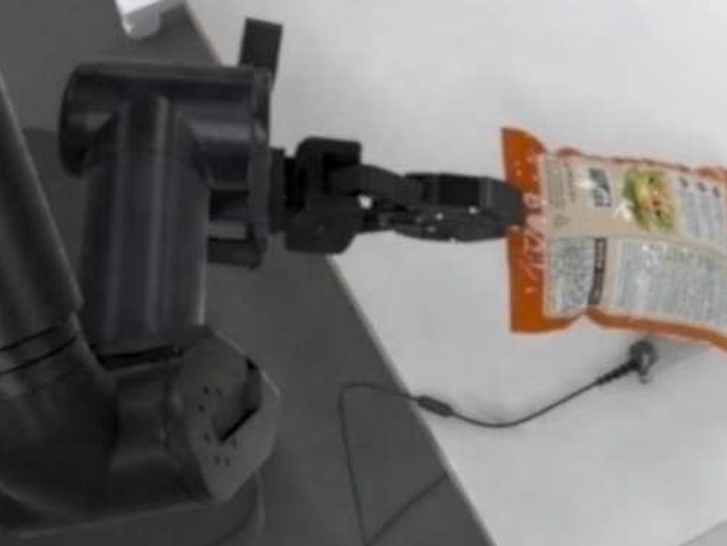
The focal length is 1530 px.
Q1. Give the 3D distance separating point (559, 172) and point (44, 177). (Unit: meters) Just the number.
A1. 0.9

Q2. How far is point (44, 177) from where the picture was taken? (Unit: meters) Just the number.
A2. 1.8

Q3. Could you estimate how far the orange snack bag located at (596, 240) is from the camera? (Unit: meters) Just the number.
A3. 1.1

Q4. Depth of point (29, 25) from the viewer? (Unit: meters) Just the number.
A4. 2.2

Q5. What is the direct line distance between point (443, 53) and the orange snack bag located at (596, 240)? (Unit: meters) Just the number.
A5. 0.3

